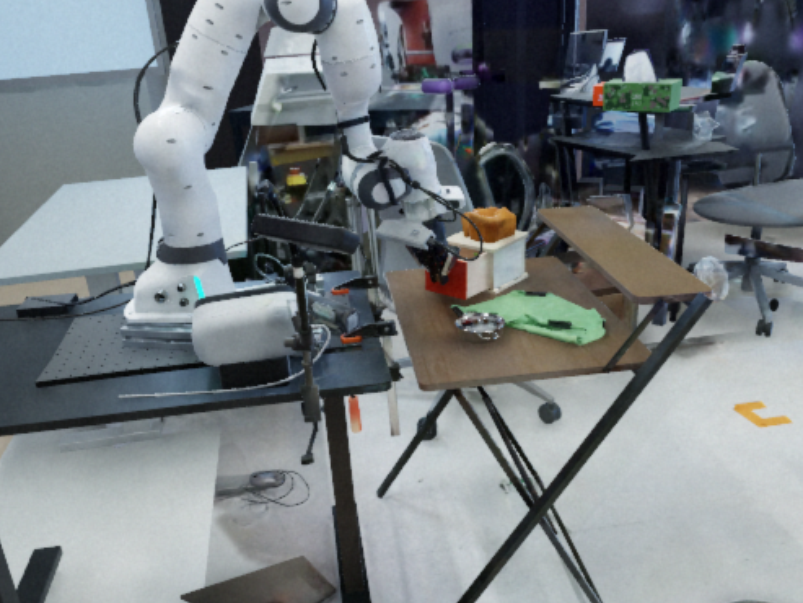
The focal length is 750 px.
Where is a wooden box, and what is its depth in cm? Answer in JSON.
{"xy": [500, 271], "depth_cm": 175.1}
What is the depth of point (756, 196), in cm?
299.7
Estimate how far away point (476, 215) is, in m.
1.73
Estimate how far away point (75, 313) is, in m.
1.69
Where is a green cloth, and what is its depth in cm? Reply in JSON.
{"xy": [583, 326], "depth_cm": 154.1}
